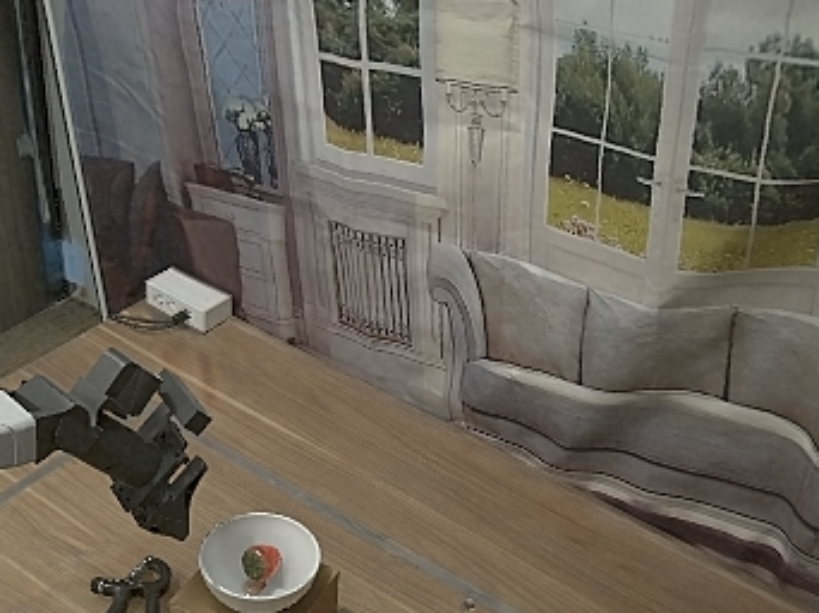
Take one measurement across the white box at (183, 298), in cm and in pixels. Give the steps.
Real size ≈ 15.9 cm
Edges: (146, 280), (227, 320)
Size in pixels = √((227 - 146)² + (320 - 280)²) = 90 px
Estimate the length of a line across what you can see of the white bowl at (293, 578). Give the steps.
Real size ≈ 14.5 cm
Edges: (198, 562), (320, 562)
Size in pixels = 320 - 198 = 122 px
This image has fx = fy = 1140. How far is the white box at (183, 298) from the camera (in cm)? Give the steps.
Distance = focal length × real size / size in pixels = 1140 × 15.9 / 90 = 201.4 cm
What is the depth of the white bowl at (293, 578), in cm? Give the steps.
Distance = focal length × real size / size in pixels = 1140 × 14.5 / 122 = 135.5 cm
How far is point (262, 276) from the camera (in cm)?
190.2
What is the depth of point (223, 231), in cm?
190.1
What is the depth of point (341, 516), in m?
1.626
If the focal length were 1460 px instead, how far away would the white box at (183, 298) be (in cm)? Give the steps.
Distance = focal length × real size / size in pixels = 1460 × 15.9 / 90 = 257.9 cm
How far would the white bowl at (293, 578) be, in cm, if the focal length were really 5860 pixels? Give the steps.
Distance = focal length × real size / size in pixels = 5860 × 14.5 / 122 = 696.5 cm
